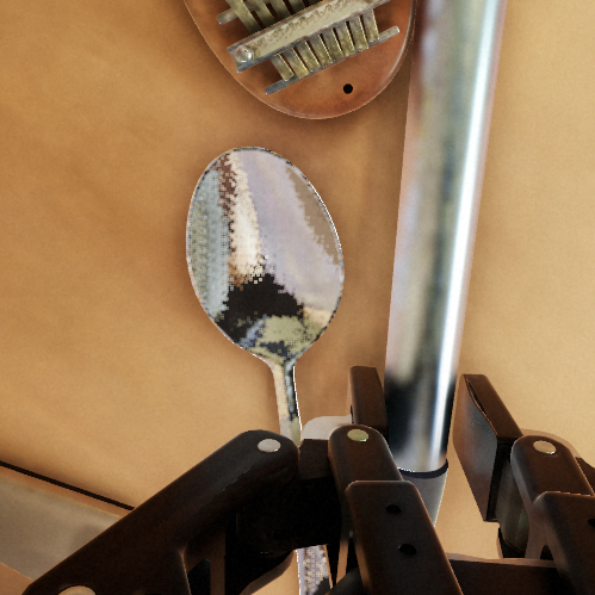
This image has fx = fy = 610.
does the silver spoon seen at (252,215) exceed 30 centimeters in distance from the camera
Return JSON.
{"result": false}
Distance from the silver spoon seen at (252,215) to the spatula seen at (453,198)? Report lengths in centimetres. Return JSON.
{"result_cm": 5.2}
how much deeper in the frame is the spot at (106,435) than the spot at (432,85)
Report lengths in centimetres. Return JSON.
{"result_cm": 5.5}
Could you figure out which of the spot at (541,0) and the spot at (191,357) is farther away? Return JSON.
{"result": "spot at (191,357)"}
